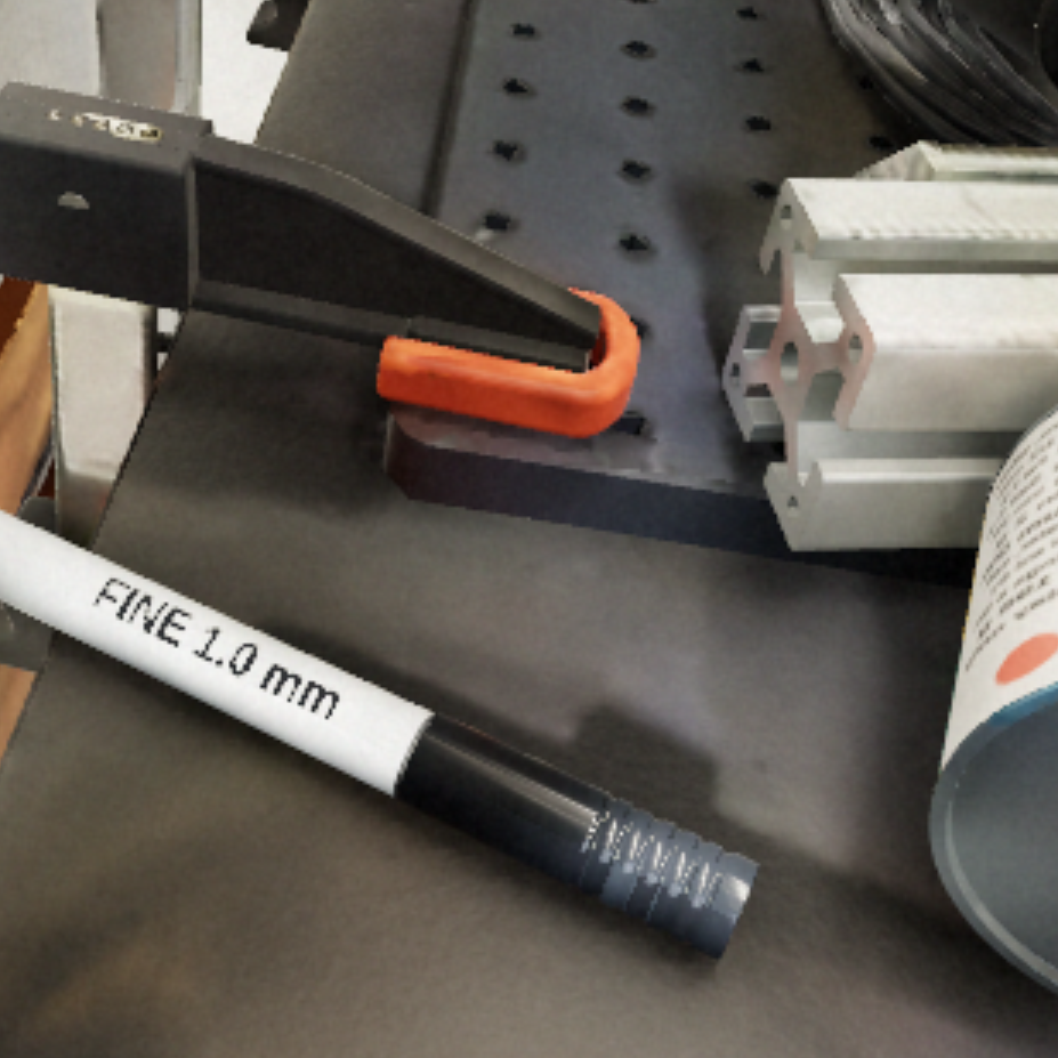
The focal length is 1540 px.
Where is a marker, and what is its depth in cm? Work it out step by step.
Position in the image: (131, 635)
Edges: (124, 663), (162, 586)
Size in pixels = √((162 - 124)² + (663 - 586)²) = 86 px
Actual size ≈ 1.2 cm
Distance from the camera = focal length × actual size / size in pixels = 1540 × 1.2 / 86 = 21.5 cm
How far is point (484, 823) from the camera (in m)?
0.190
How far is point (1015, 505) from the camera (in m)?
0.196
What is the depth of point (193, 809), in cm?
19.8
